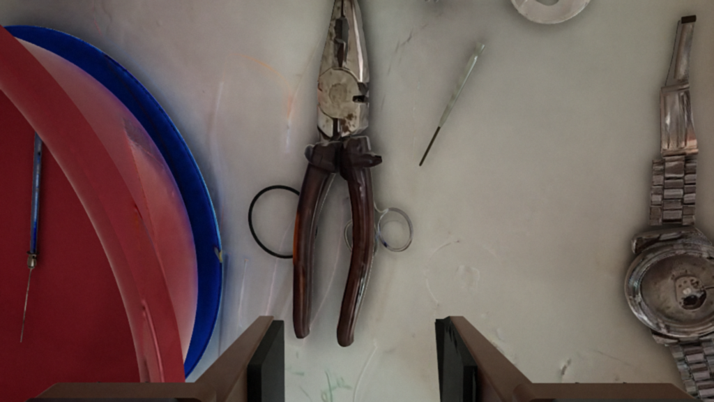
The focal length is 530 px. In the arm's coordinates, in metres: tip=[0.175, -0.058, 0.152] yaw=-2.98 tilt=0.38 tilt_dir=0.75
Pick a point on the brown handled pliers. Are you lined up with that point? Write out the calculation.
Brown handled pliers: at (336, 85)
Going straight down, the gripper lands at: (449, 213)
Error right in the picture ≈ -0.060 m
Error up in the picture ≈ 0.069 m
Picture right, in the arm's axes = (cos(yaw), sin(yaw)) = (cos(-2.98), sin(-2.98)) = (-0.987, -0.161)
Picture up, in the arm's axes = (-sin(yaw), cos(yaw)) = (0.161, -0.987)
Move = error right × picture right + error up × picture up = -0.060 × (-0.987, -0.161) + 0.069 × (0.161, -0.987) = (0.070, -0.058) m
Target = tip + move = (0.175, -0.058) + (0.070, -0.058) = (0.245, -0.116) m
Distance to move = √(0.070² + (-0.058)²) = 0.091 m
Lined up (within 0.02 m)? 0.091 ≥ 0.02, so no
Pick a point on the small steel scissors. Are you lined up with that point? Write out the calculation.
Small steel scissors: at (377, 214)
Going straight down, the gripper lands at: (449, 213)
Error right in the picture ≈ -0.040 m
Error up in the picture ≈ -0.004 m
Picture right, in the arm's axes = (cos(yaw), sin(yaw)) = (cos(-2.98), sin(-2.98)) = (-0.987, -0.161)
Picture up, in the arm's axes = (-sin(yaw), cos(yaw)) = (0.161, -0.987)
Move = error right × picture right + error up × picture up = -0.040 × (-0.987, -0.161) + (-0.004) × (0.161, -0.987) = (0.039, 0.010) m
Target = tip + move = (0.175, -0.058) + (0.039, 0.010) = (0.214, -0.048) m
Distance to move = √(0.039² + 0.010²) = 0.040 m
Lined up (within 0.02 m)? 0.040 ≥ 0.02, so no
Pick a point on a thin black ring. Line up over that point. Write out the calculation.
Thin black ring: at (276, 186)
Going straight down, the gripper lands at: (449, 213)
Error right in the picture ≈ -0.103 m
Error up in the picture ≈ 0.008 m
Picture right, in the arm's axes = (cos(yaw), sin(yaw)) = (cos(-2.98), sin(-2.98)) = (-0.987, -0.161)
Picture up, in the arm's axes = (-sin(yaw), cos(yaw)) = (0.161, -0.987)
Move = error right × picture right + error up × picture up = -0.103 × (-0.987, -0.161) + 0.008 × (0.161, -0.987) = (0.103, 0.009) m
Target = tip + move = (0.175, -0.058) + (0.103, 0.009) = (0.278, -0.049) m
Distance to move = √(0.103² + 0.009²) = 0.103 m
Lined up to begin with (within 0.02 m)? 0.103 ≥ 0.02, so no
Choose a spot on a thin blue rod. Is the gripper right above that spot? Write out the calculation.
Thin blue rod: at (35, 179)
Going straight down, the gripper lands at: (449, 213)
Error right in the picture ≈ -0.286 m
Error up in the picture ≈ 0.001 m
Picture right, in the arm's axes = (cos(yaw), sin(yaw)) = (cos(-2.98), sin(-2.98)) = (-0.987, -0.161)
Picture up, in the arm's axes = (-sin(yaw), cos(yaw)) = (0.161, -0.987)
Move = error right × picture right + error up × picture up = -0.286 × (-0.987, -0.161) + 0.001 × (0.161, -0.987) = (0.282, 0.045) m
Target = tip + move = (0.175, -0.058) + (0.282, 0.045) = (0.457, -0.013) m
Distance to move = √(0.282² + 0.045²) = 0.286 m
Lined up (within 0.02 m)? 0.286 ≥ 0.02, so no
